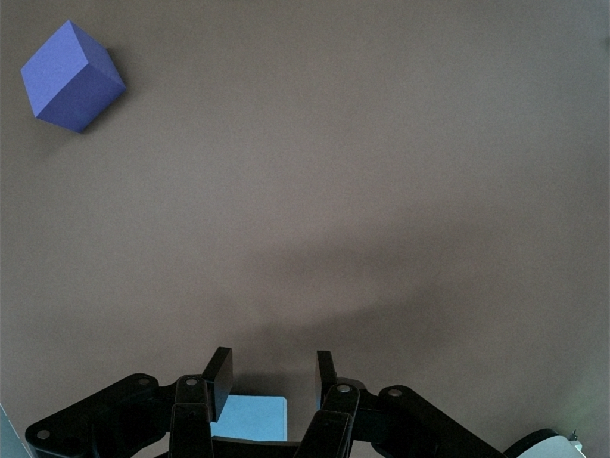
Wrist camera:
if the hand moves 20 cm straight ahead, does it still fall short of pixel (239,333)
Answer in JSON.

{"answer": false}

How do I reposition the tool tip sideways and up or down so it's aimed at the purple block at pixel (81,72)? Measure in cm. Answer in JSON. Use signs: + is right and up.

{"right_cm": -14.2, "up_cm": 18.3}

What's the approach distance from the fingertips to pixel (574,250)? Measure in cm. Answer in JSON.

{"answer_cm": 7.6}

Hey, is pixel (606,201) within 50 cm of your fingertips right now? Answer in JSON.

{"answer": true}

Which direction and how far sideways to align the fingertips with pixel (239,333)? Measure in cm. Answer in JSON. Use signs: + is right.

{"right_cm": -3.4}

